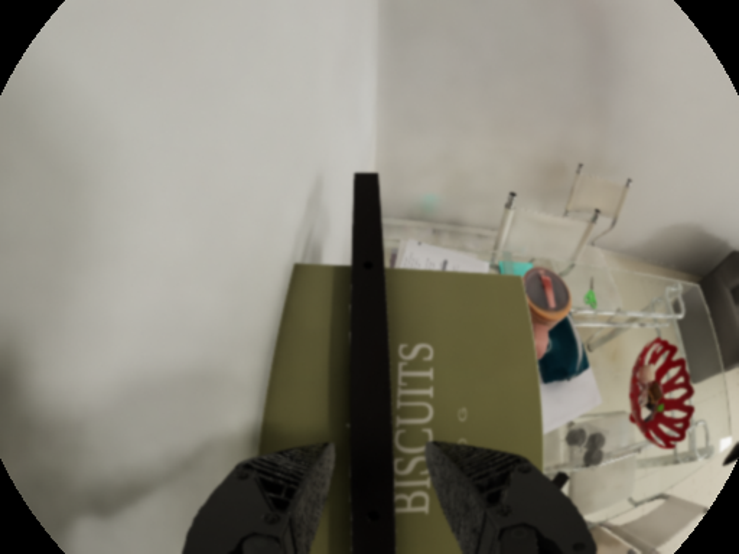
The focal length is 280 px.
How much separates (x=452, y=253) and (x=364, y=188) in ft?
1.576

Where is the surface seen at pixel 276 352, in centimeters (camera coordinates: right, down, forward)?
(-6.8, 5.5, 19.5)

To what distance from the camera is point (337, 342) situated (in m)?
0.201

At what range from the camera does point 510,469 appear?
0.070 m

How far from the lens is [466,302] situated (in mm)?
221

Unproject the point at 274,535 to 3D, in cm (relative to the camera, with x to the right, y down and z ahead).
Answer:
(-2.2, 5.9, 4.3)

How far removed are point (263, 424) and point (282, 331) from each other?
7.1 centimetres

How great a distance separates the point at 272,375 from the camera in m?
0.185

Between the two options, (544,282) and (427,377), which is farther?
(544,282)

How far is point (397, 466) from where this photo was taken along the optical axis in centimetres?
15.4

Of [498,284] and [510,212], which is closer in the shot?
[498,284]

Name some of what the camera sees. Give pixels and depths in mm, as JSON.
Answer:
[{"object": "red basket", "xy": [667, 385], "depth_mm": 463}, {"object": "black metal bar", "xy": [378, 460], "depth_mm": 138}, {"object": "chair", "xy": [582, 196], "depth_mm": 979}]

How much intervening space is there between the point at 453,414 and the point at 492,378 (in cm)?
4.1

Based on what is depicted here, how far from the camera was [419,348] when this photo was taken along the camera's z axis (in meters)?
0.200

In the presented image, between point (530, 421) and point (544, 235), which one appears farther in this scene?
point (544, 235)

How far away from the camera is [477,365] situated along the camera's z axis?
0.631 feet

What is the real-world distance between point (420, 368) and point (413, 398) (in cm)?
2.3

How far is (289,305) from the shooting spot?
217 mm
